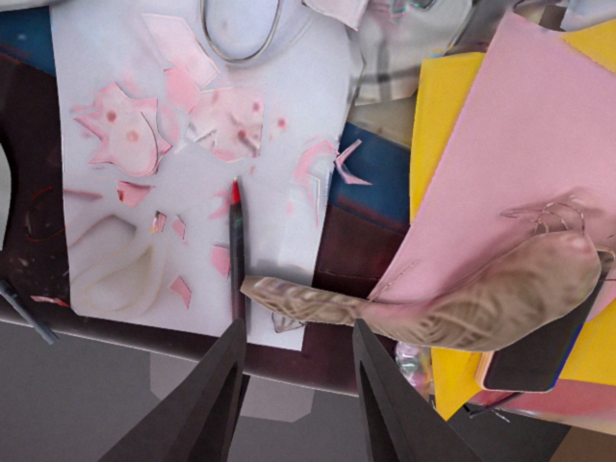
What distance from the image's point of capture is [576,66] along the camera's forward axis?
0.173 meters

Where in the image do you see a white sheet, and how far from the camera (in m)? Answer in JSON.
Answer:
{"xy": [310, 113], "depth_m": 0.181}

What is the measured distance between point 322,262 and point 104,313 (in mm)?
201

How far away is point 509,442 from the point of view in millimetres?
1284

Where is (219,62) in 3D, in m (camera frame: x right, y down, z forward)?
(-0.062, -0.118, 0.174)

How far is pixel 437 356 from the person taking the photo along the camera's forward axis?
0.693ft

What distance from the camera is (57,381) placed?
123.2 centimetres

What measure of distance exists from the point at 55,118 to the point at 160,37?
0.349 ft

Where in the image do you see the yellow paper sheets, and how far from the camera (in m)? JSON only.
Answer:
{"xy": [452, 72], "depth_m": 0.162}

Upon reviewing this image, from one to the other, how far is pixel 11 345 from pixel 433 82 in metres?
1.915

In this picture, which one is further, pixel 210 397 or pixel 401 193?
pixel 401 193

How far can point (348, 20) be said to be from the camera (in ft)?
0.424

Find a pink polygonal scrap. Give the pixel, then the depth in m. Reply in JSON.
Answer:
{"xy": [185, 93], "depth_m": 0.181}

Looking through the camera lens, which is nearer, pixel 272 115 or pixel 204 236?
pixel 272 115

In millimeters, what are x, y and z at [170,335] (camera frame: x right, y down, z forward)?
(-126, 96, 230)

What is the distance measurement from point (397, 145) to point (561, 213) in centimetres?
14.0

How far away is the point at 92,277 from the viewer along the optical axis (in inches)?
8.53

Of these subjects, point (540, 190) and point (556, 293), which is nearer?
point (556, 293)

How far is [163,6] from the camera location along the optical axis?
168 millimetres

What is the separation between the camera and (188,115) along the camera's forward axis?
0.610ft
